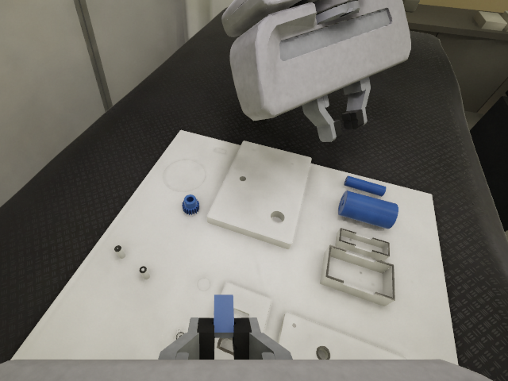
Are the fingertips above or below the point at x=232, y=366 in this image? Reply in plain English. The fingertips appear above the point at x=232, y=366 in the image.
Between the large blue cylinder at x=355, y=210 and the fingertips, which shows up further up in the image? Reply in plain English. The large blue cylinder at x=355, y=210 is further up in the image.
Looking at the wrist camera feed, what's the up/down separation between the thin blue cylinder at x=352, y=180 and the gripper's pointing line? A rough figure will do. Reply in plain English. In the tool frame, the up-or-down offset from the tool line to the thin blue cylinder at x=352, y=180 is 8 centimeters up.
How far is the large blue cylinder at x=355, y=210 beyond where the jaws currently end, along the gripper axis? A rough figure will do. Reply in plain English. The fingertips would draw level with the large blue cylinder at x=355, y=210 after a forward move of 16 centimeters.
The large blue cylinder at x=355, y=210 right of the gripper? yes
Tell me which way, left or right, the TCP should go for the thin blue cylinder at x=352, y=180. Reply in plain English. In this image, the thin blue cylinder at x=352, y=180 sits on the gripper's right.
